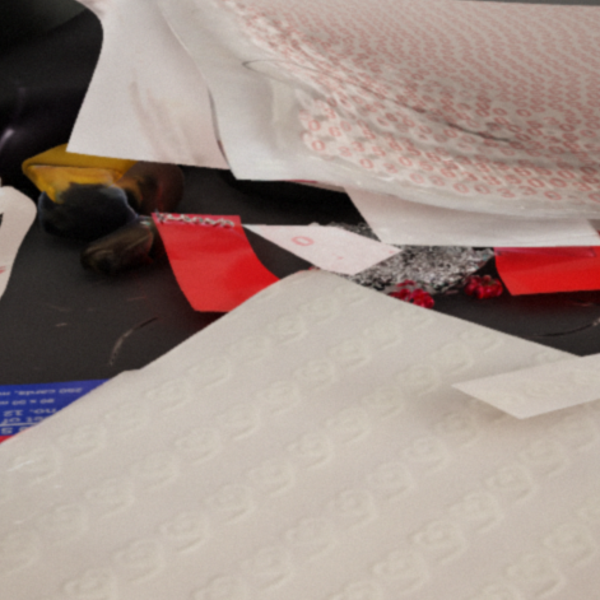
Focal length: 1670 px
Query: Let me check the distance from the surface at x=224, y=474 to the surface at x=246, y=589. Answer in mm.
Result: 44 mm
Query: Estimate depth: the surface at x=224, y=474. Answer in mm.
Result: 359 mm
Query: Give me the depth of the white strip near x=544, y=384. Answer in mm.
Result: 384 mm
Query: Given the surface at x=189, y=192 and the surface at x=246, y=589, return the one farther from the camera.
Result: the surface at x=189, y=192
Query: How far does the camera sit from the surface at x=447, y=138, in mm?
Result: 512 mm
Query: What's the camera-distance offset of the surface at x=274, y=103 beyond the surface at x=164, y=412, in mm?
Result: 85 mm
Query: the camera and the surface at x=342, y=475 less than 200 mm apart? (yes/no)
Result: no
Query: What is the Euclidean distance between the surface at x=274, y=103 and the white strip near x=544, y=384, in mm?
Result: 128 mm
